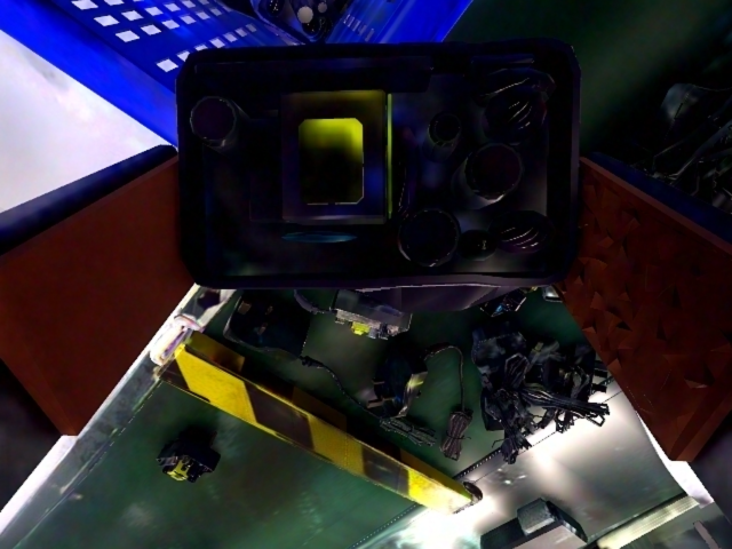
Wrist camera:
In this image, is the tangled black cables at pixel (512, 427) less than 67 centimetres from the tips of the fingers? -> yes
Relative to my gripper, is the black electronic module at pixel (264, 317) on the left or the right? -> left
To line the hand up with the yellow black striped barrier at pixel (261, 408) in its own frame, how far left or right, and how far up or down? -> 123 millimetres left, 311 millimetres down
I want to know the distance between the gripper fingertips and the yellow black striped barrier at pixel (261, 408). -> about 392 millimetres
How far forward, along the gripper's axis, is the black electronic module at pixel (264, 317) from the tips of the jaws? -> about 214 millimetres
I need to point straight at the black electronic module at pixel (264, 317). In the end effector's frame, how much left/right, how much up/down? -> 106 millimetres left, 194 millimetres down
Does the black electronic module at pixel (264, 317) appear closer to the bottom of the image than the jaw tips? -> yes
